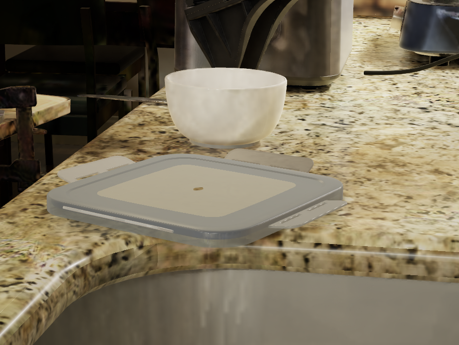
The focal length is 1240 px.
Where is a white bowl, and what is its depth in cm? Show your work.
Location: (211, 95)
Edge pixels: (168, 108), (283, 108)
Size in pixels = 283 - 168 = 115 px
Real size ~ 10.0 cm
Distance = focal length * real size / size in pixels = 1240 * 10.0 / 115 = 107.8 cm
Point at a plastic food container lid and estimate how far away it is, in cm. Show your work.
Location: (229, 195)
Edge pixels: (47, 208), (343, 191)
Size in pixels = sqrt((343 - 47)**2 + (208 - 191)**2) = 296 px
Real size ~ 21.3 cm
Distance = focal length * real size / size in pixels = 1240 * 21.3 / 296 = 89.2 cm
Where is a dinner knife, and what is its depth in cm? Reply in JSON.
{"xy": [161, 101], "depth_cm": 125.6}
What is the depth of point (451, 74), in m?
1.468
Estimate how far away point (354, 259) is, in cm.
83.5
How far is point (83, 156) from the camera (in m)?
1.040
